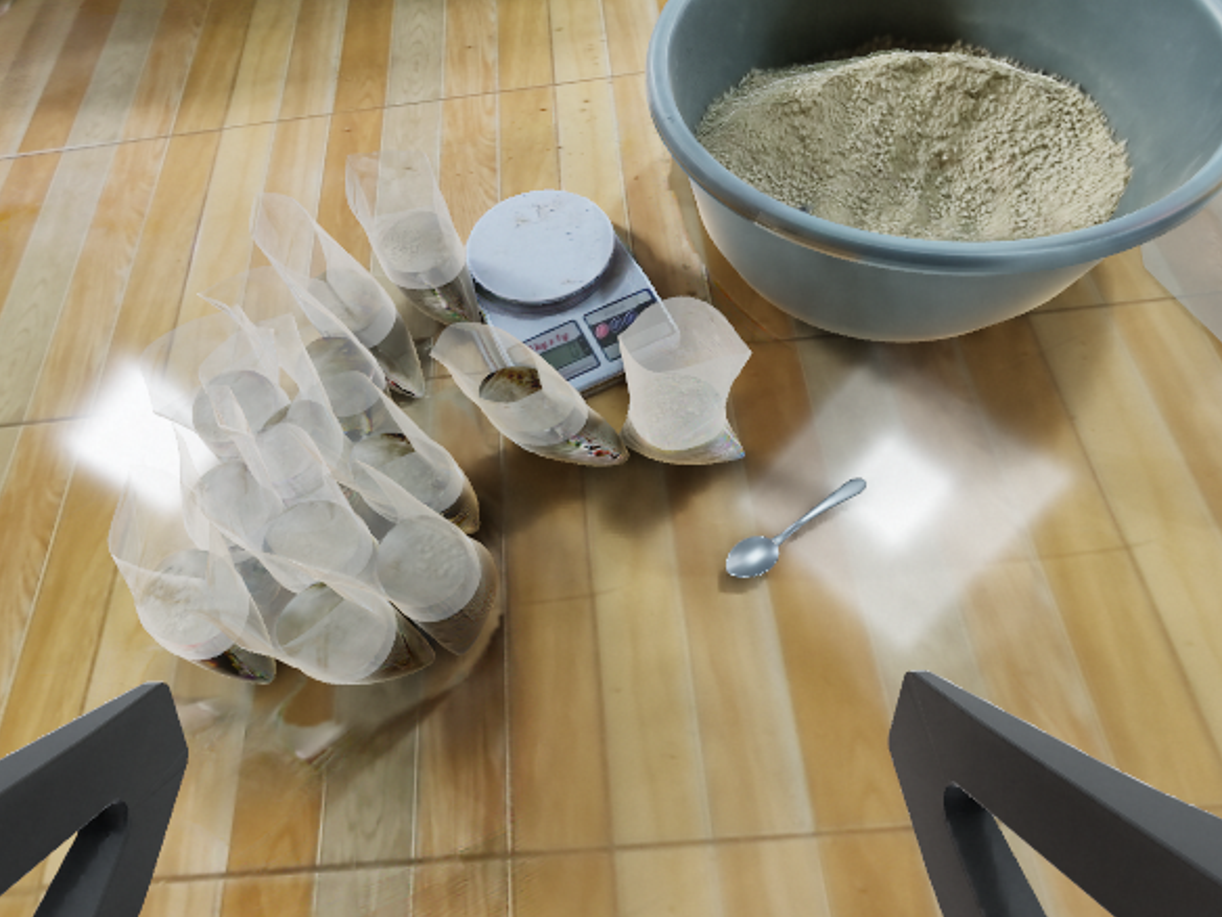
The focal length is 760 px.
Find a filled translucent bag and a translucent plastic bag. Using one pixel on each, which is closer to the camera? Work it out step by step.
Filled translucent bag: pixel (377, 650), depth ≈ 47.3 cm
Translucent plastic bag: pixel (672, 348), depth ≈ 54.3 cm
Comparison: 47.3 < 54.3
Closer to the camera: filled translucent bag
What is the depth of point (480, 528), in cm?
61.5
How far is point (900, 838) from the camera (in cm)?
48.2
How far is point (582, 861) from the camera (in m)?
0.495
